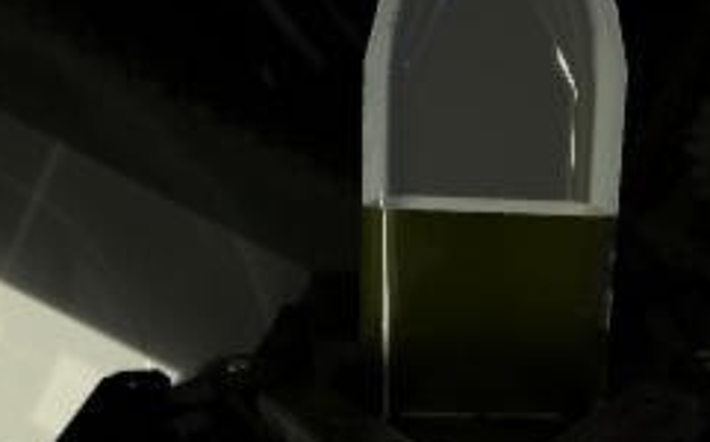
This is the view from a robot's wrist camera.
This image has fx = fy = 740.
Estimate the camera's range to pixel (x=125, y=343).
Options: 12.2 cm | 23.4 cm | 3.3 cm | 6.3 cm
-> 23.4 cm
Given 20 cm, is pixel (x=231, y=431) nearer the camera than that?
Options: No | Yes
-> Yes
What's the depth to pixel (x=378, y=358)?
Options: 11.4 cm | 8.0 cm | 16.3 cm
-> 16.3 cm
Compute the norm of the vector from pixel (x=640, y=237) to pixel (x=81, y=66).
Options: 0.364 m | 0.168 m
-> 0.168 m
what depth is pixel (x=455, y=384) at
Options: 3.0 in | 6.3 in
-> 6.3 in
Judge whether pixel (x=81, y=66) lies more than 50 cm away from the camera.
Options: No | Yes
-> No
